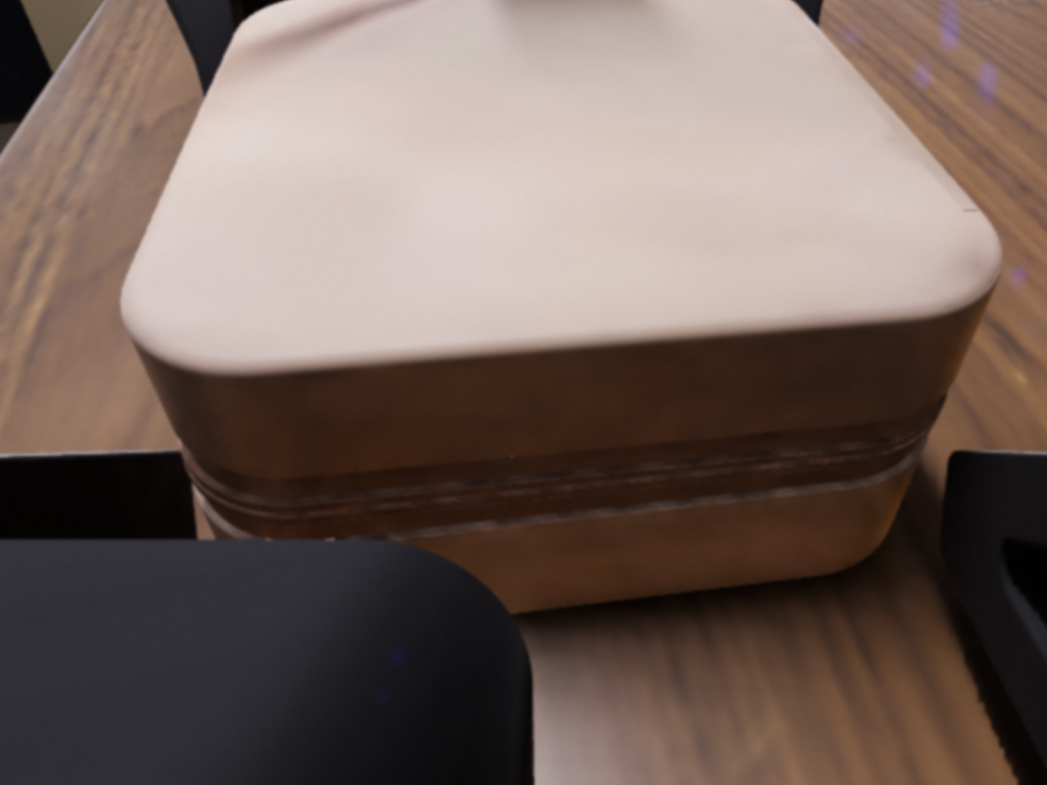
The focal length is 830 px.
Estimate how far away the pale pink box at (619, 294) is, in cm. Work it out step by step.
Physical size ≈ 8.9 cm
Opposite edges: (121, 314), (998, 280)
Size in the image = √((998 - 121)² + (314 - 280)²) = 878 px
Distance = focal length × physical size / size in the image = 830 × 8.9 / 878 = 8.4 cm
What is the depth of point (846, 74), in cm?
12.4
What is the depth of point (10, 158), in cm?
20.1
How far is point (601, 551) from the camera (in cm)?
10.3
